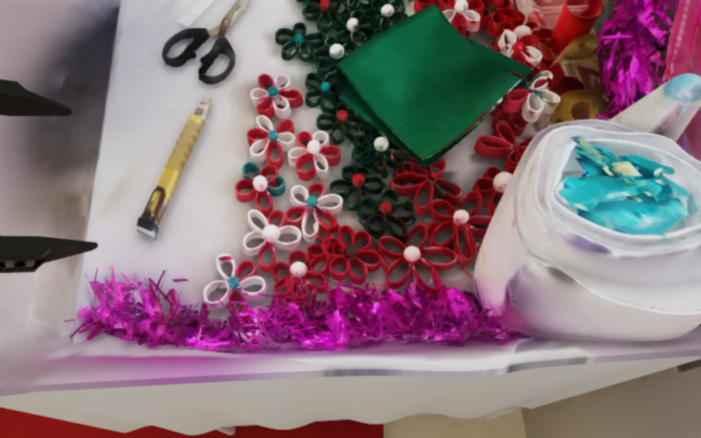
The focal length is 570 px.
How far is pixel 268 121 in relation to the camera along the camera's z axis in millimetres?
526

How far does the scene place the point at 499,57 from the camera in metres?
0.53

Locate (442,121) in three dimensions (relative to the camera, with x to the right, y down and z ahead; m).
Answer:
(0.080, -0.085, 0.498)

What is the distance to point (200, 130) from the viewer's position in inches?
20.79

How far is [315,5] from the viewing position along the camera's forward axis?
59.0 centimetres

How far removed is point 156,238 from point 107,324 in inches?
3.18

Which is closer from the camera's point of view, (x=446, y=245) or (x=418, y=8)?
(x=446, y=245)

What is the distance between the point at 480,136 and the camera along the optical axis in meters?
0.52

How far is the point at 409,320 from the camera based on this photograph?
17.74 inches

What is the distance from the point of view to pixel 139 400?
0.45 m

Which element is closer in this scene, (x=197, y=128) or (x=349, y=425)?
(x=197, y=128)

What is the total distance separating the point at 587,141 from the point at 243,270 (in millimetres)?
283

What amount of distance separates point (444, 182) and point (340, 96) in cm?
12.5

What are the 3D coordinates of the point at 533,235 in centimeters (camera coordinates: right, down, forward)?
(11.7, 1.1, 36.4)

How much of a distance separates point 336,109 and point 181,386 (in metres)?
0.28

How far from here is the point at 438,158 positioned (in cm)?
49.8

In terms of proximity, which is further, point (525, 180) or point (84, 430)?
point (84, 430)
